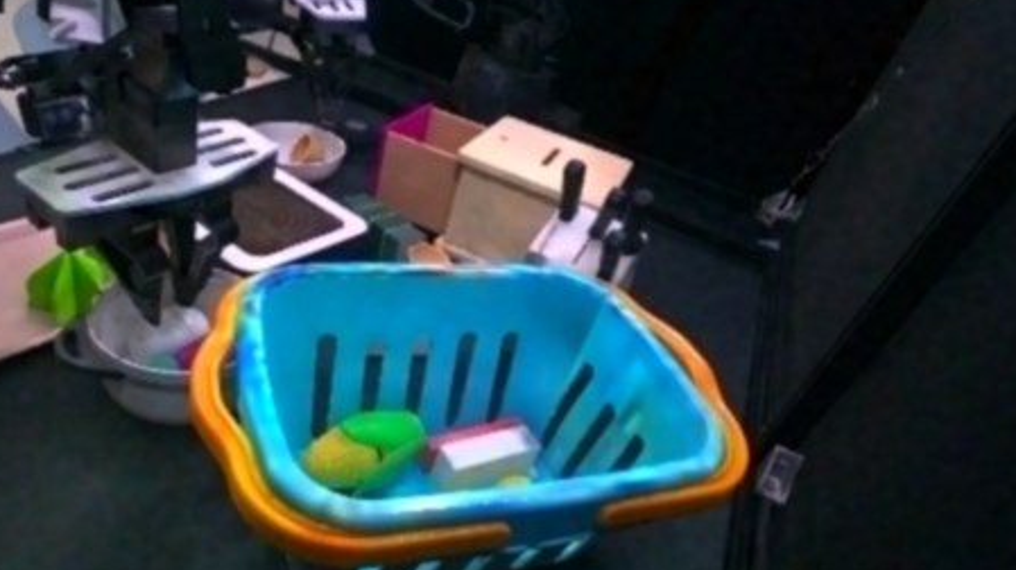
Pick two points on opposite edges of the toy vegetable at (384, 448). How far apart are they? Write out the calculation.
Physical size ≈ 4.2 cm
Endpoints: (378, 411), (390, 479)
Size in pixels = sqrt((390 - 378)^2 + (479 - 411)^2) = 69 px
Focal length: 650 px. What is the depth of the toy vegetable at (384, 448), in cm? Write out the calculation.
Distance from the camera = focal length * physical size / size in pixels = 650 * 4.2 / 69 = 39.6 cm
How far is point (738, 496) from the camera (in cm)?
48.3
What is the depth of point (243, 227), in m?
0.570
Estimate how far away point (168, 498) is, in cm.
38.5
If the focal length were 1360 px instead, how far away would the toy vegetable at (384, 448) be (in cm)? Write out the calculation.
Distance from the camera = focal length * physical size / size in pixels = 1360 * 4.2 / 69 = 82.8 cm
